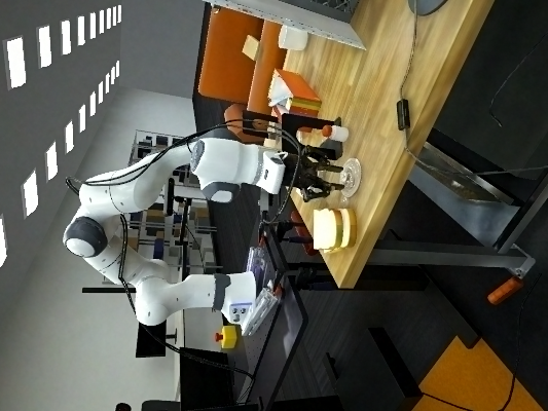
**Question:** The book holder box at x=308, y=97 or the surface at x=357, y=40, farther from camera?
**Answer:** the book holder box at x=308, y=97

**Question:** Checking: how far is the surface at x=436, y=356 from my camera right now?
**Answer:** 145.1 cm

**Question:** Hey, which is nearer the camera, the clear plastic lid at x=354, y=173 or the lamp cable at x=404, y=116?
**Answer:** the lamp cable

